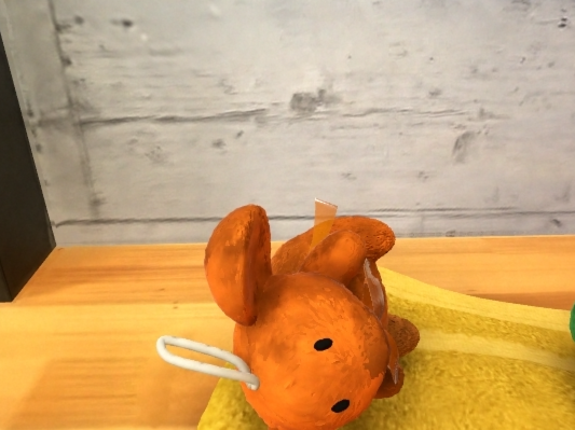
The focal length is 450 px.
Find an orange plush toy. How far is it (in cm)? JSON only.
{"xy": [289, 317], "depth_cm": 9.0}
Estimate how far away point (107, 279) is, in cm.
21.0
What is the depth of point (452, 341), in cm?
15.2
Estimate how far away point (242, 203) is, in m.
0.23
